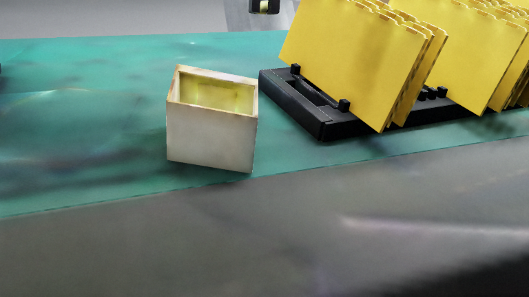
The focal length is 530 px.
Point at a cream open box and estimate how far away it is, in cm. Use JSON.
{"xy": [203, 112], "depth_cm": 47.3}
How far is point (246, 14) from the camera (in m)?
1.19
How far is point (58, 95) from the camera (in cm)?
59.9
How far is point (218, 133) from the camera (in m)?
0.48
